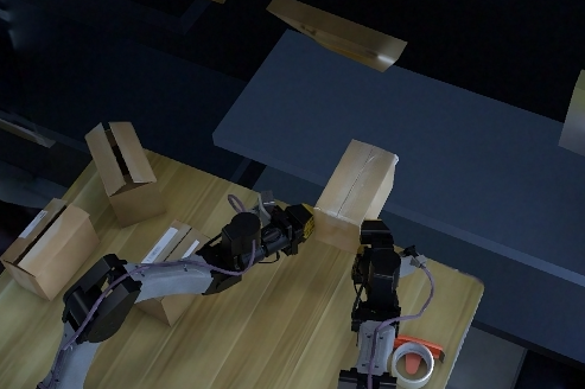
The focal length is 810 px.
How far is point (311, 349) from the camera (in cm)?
173.0
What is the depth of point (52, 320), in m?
1.75
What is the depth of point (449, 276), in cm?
184.0
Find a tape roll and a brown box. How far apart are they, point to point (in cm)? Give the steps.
Tape roll: pixel (411, 344), depth ~ 168.6 cm
Brown box: pixel (362, 163), depth ~ 168.1 cm
Gap in the image plane ~ 39.0 cm
Depth gap = 168.6 - 168.1 = 0.5 cm
Total distance = sqrt(gap in the image plane**2 + depth gap**2) = sqrt(39.0**2 + 0.5**2) = 39.0 cm
